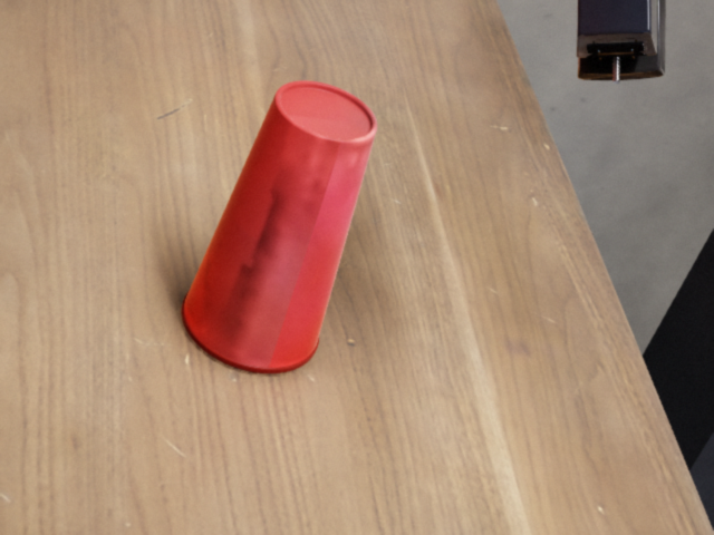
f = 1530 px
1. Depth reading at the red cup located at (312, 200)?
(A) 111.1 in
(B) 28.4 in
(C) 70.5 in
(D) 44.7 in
B
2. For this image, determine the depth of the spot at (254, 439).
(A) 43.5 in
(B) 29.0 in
B
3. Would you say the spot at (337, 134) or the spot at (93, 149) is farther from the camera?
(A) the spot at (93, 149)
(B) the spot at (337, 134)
A
